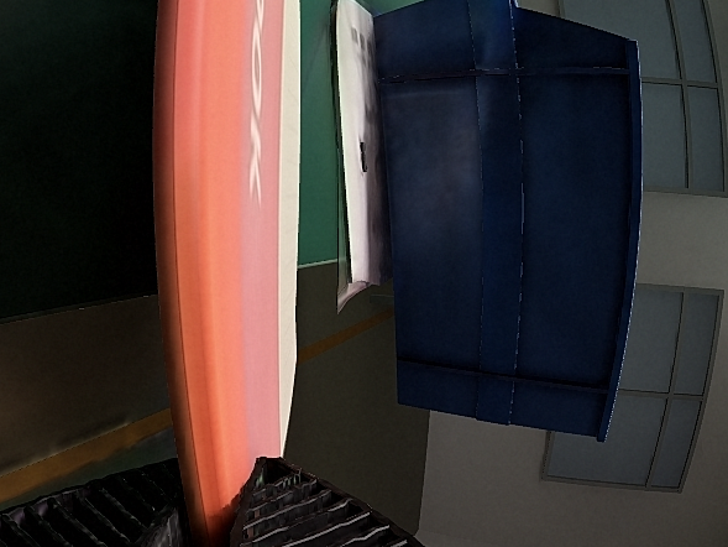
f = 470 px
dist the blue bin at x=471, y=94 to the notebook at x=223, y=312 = 11.9 inches
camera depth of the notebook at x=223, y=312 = 2.1 inches
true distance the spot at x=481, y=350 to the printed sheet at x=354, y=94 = 8.5 inches
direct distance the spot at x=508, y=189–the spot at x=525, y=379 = 5.8 inches
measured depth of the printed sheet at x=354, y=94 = 11.3 inches
